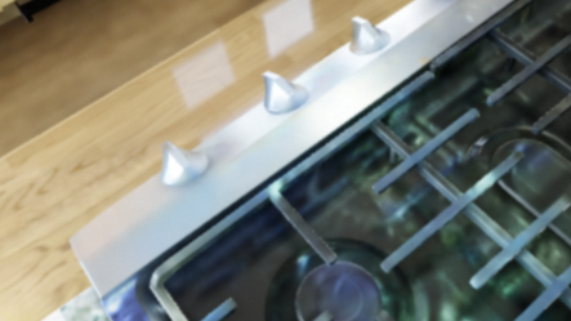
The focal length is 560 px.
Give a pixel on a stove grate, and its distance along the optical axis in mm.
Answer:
(511, 250), 448 mm

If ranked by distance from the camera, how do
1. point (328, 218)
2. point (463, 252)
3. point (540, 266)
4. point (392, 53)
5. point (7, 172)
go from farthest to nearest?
point (7, 172) → point (392, 53) → point (328, 218) → point (463, 252) → point (540, 266)

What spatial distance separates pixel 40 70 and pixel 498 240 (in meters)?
1.807

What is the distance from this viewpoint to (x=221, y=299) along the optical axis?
50.5 centimetres

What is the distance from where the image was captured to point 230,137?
579mm

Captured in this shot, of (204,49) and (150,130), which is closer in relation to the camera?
(150,130)

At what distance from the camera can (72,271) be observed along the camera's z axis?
152.2 cm

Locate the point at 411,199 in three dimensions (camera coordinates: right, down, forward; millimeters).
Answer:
(122, 37, 535)

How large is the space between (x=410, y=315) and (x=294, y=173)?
161 mm

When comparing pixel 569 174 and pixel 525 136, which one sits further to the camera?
pixel 525 136

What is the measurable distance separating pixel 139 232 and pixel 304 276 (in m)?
0.153

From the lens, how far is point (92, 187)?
5.435ft

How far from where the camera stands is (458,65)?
0.599m

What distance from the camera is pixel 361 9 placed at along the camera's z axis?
1923mm

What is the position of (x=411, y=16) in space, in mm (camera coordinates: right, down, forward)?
(146, -167, 640)

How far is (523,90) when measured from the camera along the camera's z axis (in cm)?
58.7

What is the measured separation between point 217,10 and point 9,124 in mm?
762

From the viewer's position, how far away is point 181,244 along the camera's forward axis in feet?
1.654
